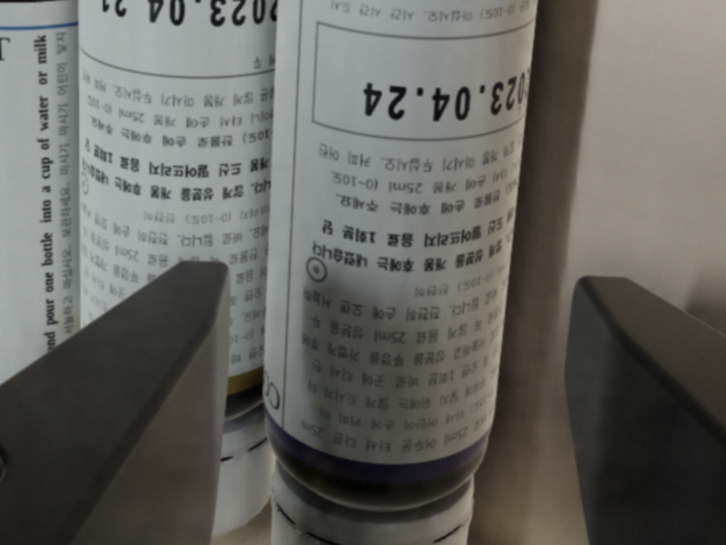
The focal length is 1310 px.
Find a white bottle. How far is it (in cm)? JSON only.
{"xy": [399, 341], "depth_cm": 12.0}
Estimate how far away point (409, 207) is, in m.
0.115
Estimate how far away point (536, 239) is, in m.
0.135
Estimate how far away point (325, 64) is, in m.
0.114
